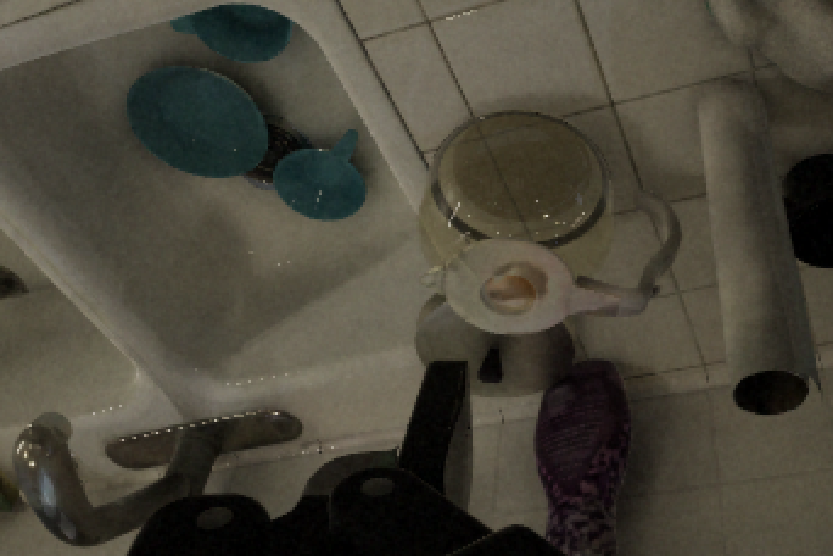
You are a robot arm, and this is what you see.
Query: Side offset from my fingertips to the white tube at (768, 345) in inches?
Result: right: 3.5 in
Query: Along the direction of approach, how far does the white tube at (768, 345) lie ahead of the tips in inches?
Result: 12.0 in
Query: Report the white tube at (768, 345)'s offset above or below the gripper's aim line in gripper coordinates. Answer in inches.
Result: down: 4.9 in
